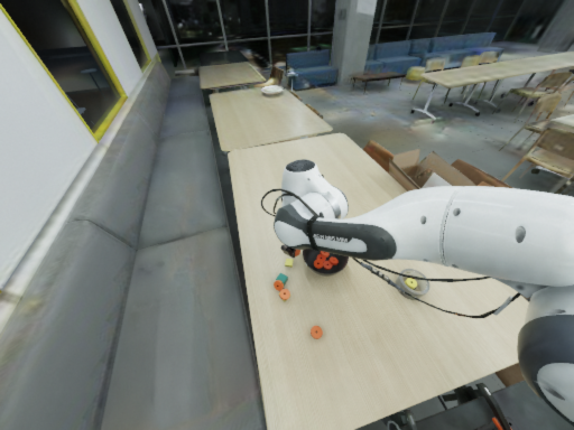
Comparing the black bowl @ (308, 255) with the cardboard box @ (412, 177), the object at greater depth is the cardboard box.
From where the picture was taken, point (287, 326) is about 68 cm away.
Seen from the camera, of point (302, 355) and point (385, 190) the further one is point (385, 190).
